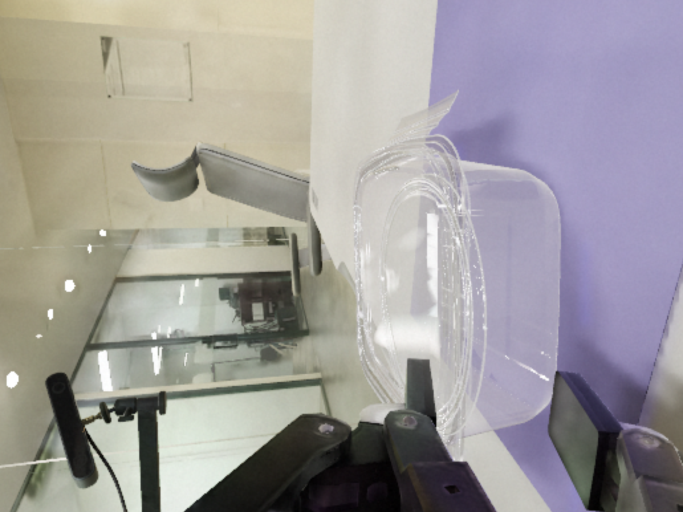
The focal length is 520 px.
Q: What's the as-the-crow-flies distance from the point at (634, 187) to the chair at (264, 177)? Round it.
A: ~1.54 metres
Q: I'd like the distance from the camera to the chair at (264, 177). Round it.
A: ~1.68 metres
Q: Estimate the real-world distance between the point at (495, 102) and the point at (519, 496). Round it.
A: ~0.23 metres
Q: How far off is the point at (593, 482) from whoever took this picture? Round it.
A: ~0.12 metres
